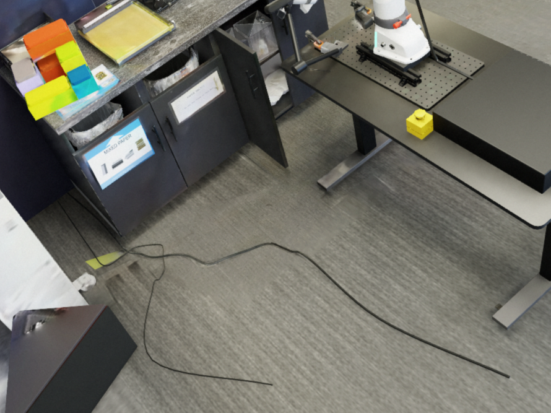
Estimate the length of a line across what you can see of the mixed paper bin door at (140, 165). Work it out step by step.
Actual size ≈ 40.0 cm
Endpoints: (95, 193), (169, 148)
Apparent size = √((169 - 95)² + (193 - 148)²) = 87 px
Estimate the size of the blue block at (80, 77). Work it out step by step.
Actual size ≈ 12.3 cm
Endpoints: (76, 68), (88, 94)
Apparent size = √((88 - 76)² + (94 - 68)²) = 29 px
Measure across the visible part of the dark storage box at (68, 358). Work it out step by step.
Actual size ≈ 51.0 cm
Endpoints: (9, 358), (129, 358)
Apparent size = 129 - 9 = 120 px
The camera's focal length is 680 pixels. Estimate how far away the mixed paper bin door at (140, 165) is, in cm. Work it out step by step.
Depth = focal length × actual size / apparent size = 680 × 40.0 / 87 = 312.6 cm
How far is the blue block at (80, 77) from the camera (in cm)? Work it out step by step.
Depth = focal length × actual size / apparent size = 680 × 12.3 / 29 = 288.4 cm
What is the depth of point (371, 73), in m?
2.58
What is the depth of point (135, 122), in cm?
296.4
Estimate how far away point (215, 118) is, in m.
3.25
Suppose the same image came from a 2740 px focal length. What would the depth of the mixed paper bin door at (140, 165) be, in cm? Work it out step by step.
Depth = focal length × actual size / apparent size = 2740 × 40.0 / 87 = 1259.8 cm
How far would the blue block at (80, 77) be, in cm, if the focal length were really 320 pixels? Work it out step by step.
Depth = focal length × actual size / apparent size = 320 × 12.3 / 29 = 135.7 cm
